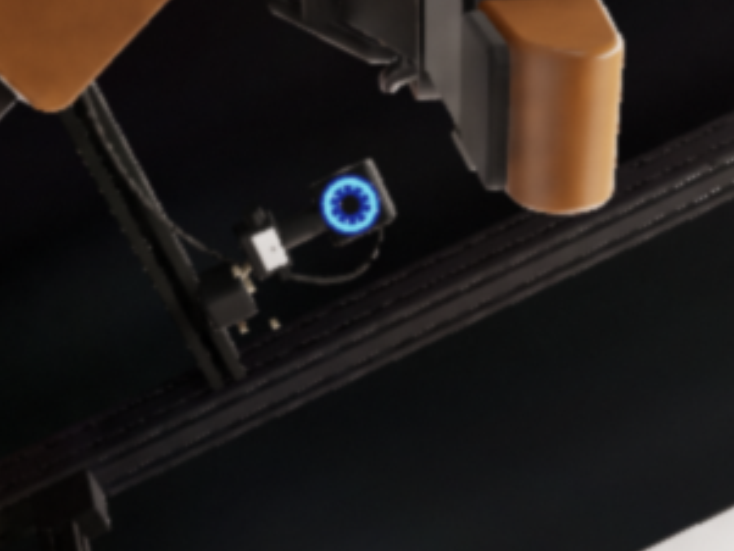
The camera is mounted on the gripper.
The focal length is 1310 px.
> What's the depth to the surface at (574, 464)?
Roughly 134.1 centimetres
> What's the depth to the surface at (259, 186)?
Roughly 161.8 centimetres
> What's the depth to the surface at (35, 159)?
Roughly 145.8 centimetres
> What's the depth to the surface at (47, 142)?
Roughly 145.5 centimetres
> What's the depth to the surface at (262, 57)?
Roughly 146.3 centimetres
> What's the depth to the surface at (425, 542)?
Roughly 132.5 centimetres
